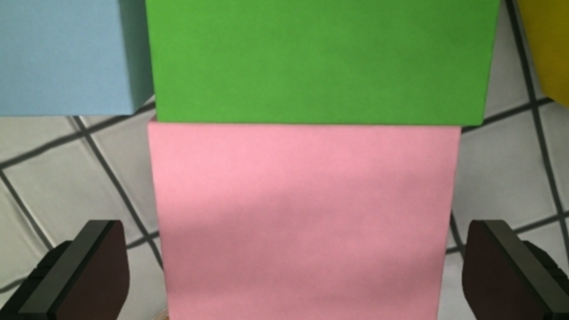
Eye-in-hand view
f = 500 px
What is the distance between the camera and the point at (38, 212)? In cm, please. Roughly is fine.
20
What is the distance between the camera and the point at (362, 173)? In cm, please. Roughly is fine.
11
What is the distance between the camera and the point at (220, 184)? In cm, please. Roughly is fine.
11
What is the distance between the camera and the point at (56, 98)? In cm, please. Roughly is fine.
11
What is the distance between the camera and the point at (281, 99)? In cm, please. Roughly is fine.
11
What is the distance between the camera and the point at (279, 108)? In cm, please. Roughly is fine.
11
